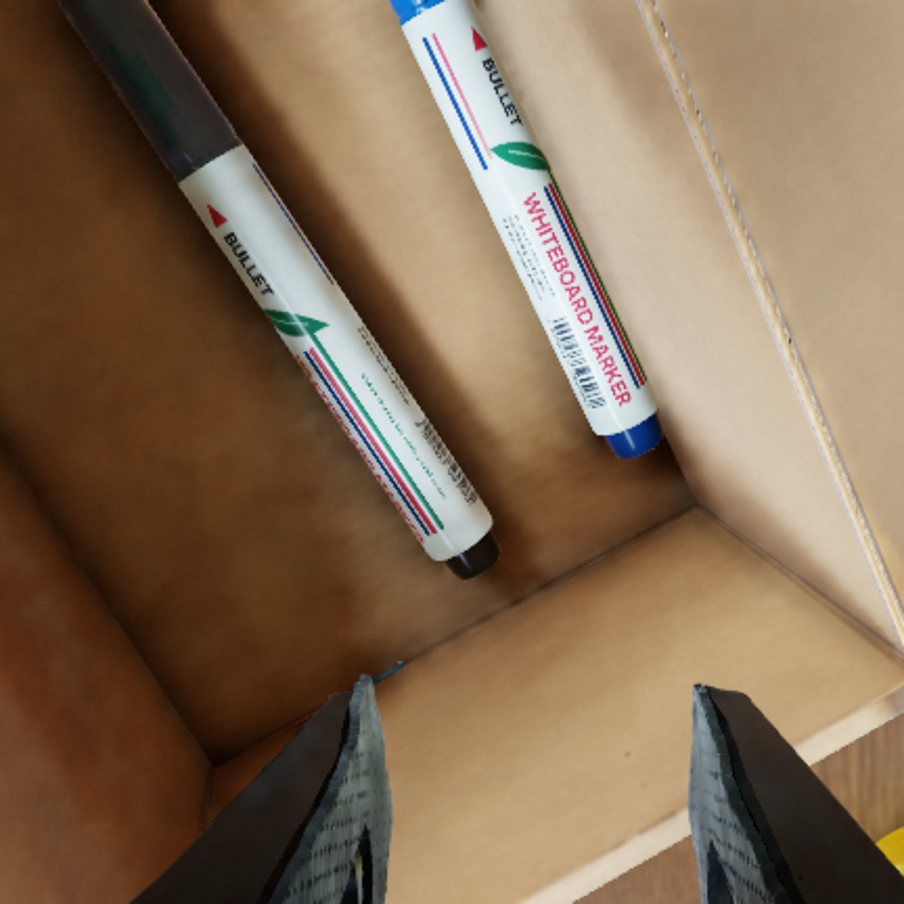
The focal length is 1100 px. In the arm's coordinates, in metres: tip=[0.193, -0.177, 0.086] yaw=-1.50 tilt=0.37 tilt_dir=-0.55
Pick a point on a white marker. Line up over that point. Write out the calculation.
White marker: at (570, 285)
Going straight down, the gripper lands at: (410, 441)
Offset right in the image ≈ 0.033 m
Offset up in the image ≈ 0.032 m
Image right, in the arm's axes = (cos(yaw), sin(yaw)) = (cos(-1.50), sin(-1.50)) = (0.071, -0.997)
Image up, in the arm's axes = (-sin(yaw), cos(yaw)) = (0.997, 0.071)
Move = offset right · image right + offset up · image up = 0.033 · (0.071, -0.997) + 0.032 · (0.997, 0.071) = (0.034, -0.031) m
Goal = tip + move = (0.193, -0.177) + (0.034, -0.031) = (0.227, -0.208) m
Length of the move = √(0.034² + (-0.031)²) = 0.046 m
Lined up before moving (within 0.02 m)? 0.046 ≥ 0.02, so no
